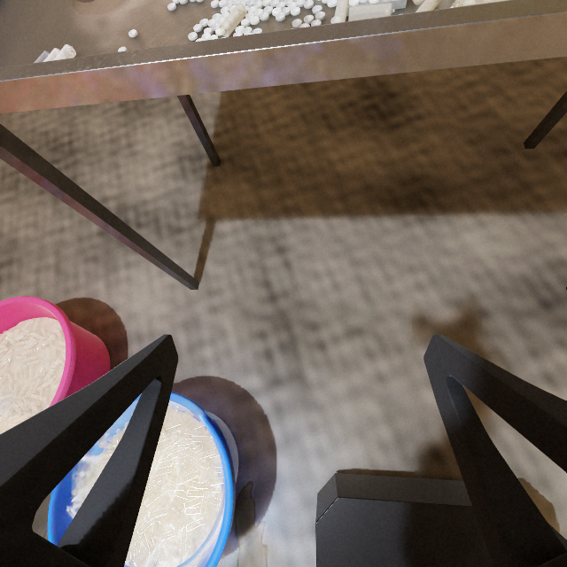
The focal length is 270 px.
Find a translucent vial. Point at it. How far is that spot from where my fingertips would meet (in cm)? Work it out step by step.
Where the fingertips would meet: pixel (301, 347), depth ~ 10.7 cm
Translucent vial: pixel (229, 23), depth ~ 36.1 cm
Forward = object depth - fingertip depth = 36.1 - 10.7 = 25.4 cm
Right of the fingertips ~ -7.8 cm
Down from the fingertips ~ -36.8 cm
Straight-line distance = sqrt(forward**2 + right**2 + down**2) = sqrt(25.4**2 + (-7.8)**2 + (-36.8)**2) = 45.4 cm
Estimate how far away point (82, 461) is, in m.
0.84
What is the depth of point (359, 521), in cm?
71.8
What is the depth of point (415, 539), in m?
0.69
